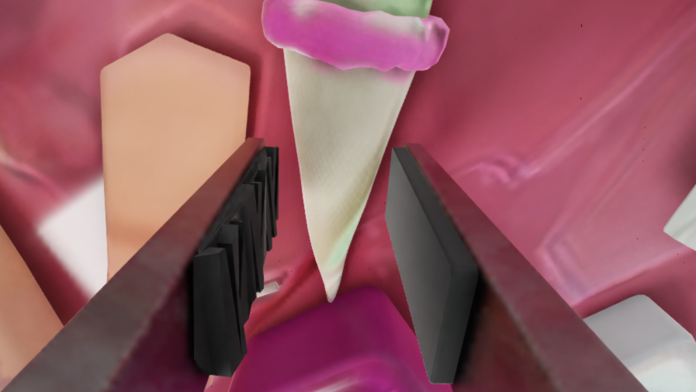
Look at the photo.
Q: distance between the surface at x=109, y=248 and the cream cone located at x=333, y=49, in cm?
9.9

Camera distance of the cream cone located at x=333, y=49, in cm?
6.6

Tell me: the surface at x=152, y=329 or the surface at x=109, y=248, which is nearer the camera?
surface at x=152, y=329

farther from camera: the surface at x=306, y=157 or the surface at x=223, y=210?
surface at x=306, y=157

